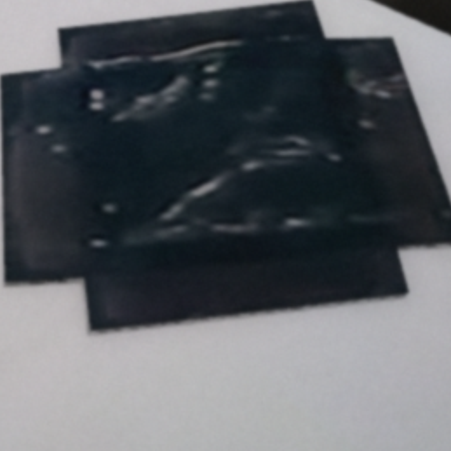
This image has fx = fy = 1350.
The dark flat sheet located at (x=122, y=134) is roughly 151 mm across.
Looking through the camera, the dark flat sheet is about 490 mm away.
